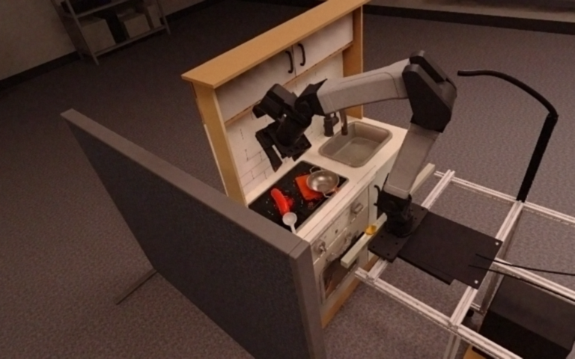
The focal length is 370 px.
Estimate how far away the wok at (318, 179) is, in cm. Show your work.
Real span ≈ 8.8 cm
Endpoints: (308, 176), (335, 186)
Span in the image = √((335 - 308)² + (186 - 176)²) = 29 px
Distance = focal length × real span / span in the image = 370 × 8.8 / 29 = 112.3 cm
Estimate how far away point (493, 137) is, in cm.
221.8
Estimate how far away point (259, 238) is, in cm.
69.4
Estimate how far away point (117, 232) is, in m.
2.025
